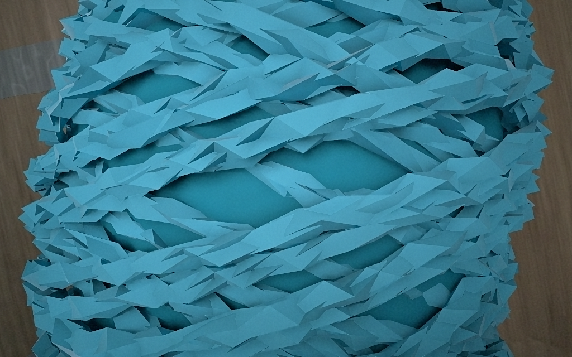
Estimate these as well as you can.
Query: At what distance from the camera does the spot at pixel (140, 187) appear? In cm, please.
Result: approx. 4.7cm
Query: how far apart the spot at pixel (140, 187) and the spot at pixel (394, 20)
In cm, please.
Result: approx. 3.8cm
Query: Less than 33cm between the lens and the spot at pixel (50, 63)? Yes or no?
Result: yes
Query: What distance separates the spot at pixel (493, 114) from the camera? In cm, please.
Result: approx. 6.1cm
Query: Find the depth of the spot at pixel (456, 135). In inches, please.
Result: approx. 2.1in
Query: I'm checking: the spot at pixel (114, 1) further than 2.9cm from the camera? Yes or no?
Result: yes
